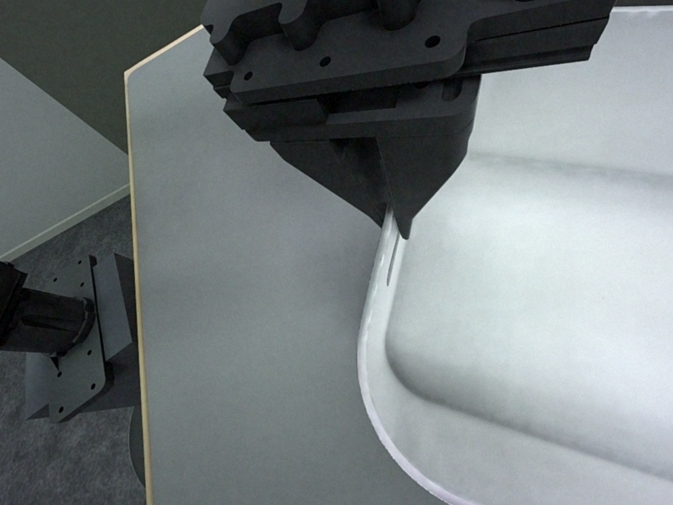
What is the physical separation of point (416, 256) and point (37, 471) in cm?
184.3

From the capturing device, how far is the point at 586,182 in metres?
0.193

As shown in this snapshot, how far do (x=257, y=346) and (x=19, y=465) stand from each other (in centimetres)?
178.8

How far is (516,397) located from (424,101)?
0.616 ft

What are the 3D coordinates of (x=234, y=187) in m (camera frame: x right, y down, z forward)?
(-0.133, -0.084, 0.337)

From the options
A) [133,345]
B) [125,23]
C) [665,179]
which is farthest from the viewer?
[125,23]

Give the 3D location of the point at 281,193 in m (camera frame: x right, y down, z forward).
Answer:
(-0.066, -0.070, 0.312)

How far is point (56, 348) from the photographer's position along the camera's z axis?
0.934ft

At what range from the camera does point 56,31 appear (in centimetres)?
71.1

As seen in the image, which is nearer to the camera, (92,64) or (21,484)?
(92,64)

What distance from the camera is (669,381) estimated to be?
0.155 meters

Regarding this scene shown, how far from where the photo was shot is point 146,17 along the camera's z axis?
763mm

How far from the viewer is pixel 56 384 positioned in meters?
0.282

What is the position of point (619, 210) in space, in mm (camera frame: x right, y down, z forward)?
(196, -29, 185)

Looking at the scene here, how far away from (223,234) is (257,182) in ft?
0.254

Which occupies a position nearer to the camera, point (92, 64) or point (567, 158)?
point (567, 158)

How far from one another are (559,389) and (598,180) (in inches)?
5.86

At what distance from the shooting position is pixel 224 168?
35.7 cm

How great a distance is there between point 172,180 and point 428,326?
389 millimetres

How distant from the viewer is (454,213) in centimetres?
20.1

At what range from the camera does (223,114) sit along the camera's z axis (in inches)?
16.12

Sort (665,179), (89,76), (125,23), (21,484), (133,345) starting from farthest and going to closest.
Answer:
(21,484) > (89,76) > (125,23) > (133,345) > (665,179)

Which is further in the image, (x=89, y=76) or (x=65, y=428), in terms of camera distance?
(x=65, y=428)
